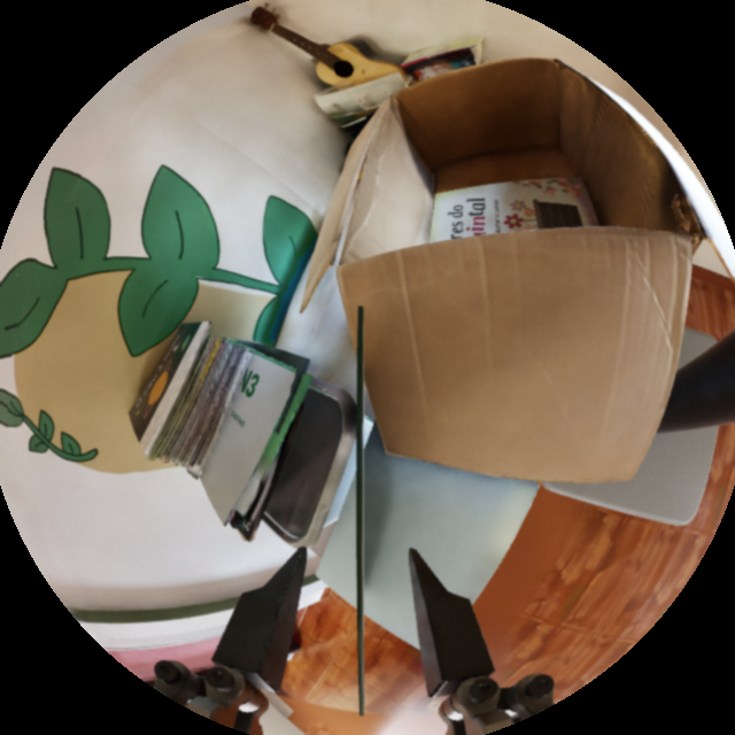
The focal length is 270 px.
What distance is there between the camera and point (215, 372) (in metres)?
0.336

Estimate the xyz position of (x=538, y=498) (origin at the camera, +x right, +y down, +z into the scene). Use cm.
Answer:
(61.0, 47.1, 73.4)

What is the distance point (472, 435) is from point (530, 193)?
0.373 metres

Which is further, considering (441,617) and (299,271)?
(299,271)

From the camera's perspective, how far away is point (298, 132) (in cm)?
47.8

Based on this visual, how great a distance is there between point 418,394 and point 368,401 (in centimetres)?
19.0

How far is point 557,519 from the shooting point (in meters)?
0.664

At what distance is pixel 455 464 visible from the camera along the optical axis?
239mm

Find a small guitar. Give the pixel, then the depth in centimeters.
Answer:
(351, 70), 40.9 centimeters

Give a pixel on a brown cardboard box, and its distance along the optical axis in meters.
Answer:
(583, 320), 0.126 meters

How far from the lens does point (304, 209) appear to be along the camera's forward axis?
22.64 inches

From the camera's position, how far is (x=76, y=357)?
10.62 inches

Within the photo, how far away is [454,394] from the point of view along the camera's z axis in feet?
0.679

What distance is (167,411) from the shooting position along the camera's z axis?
11.06 inches

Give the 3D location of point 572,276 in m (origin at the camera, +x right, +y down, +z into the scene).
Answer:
(0.123, -0.055, 0.119)

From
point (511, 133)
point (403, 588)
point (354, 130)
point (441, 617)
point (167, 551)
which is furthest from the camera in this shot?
point (354, 130)

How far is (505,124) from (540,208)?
0.216 meters

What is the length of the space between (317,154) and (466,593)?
2.998 feet

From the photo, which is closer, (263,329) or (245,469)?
(245,469)

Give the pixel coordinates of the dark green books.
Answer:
[361, 484]
